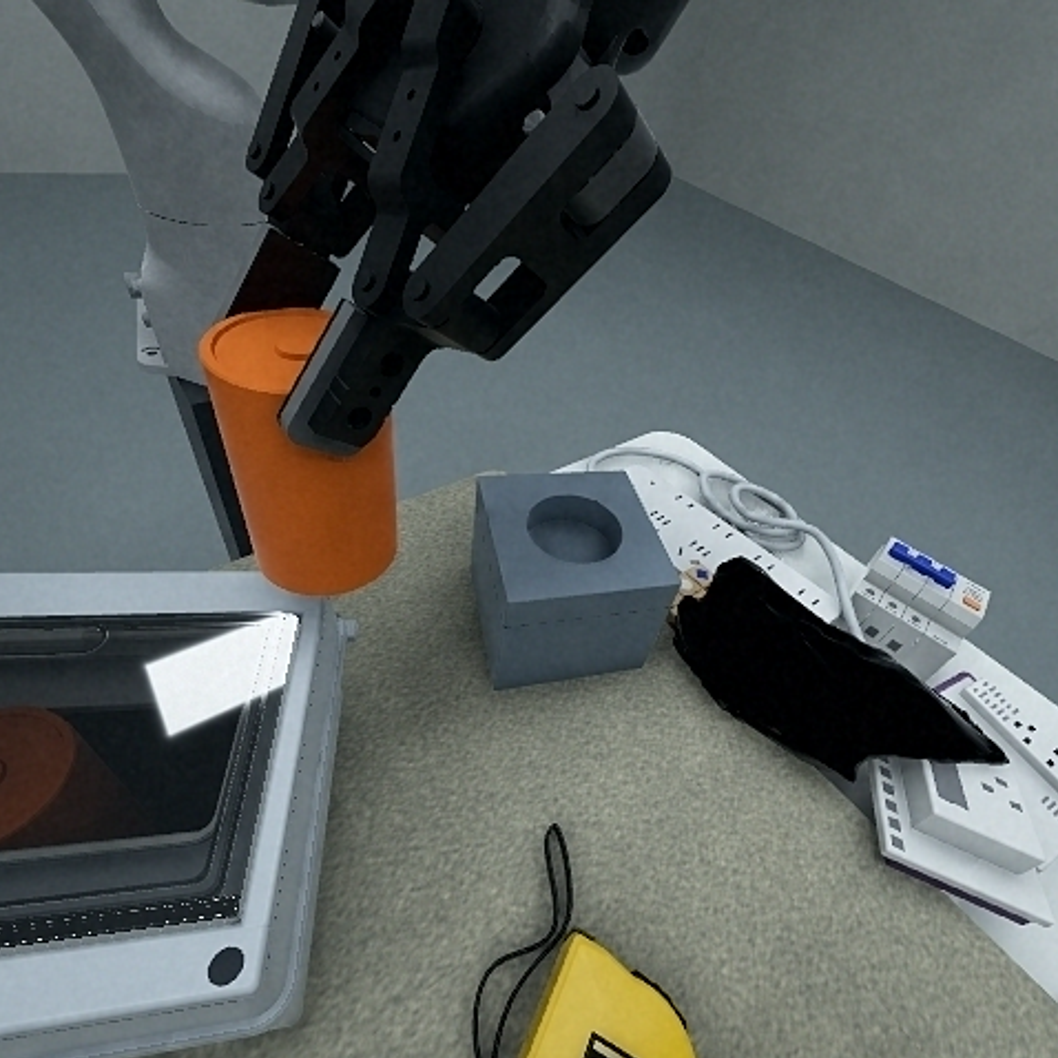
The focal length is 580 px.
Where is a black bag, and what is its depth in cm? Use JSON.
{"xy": [764, 645], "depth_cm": 32.0}
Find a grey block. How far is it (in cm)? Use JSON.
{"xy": [556, 585], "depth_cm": 28.2}
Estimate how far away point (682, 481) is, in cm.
57.3
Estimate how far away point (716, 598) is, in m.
0.332
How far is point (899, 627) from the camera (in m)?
0.435
